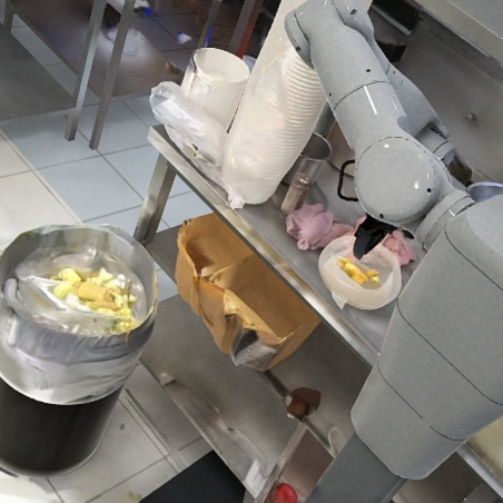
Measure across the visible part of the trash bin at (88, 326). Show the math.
Actual span: about 62.9 cm
Edges: (62, 473), (77, 225)
Apparent span = sqrt((77 - 62)^2 + (473 - 225)^2) = 248 px
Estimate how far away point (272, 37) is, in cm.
144.2
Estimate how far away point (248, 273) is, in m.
1.851
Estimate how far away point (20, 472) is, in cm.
194.8
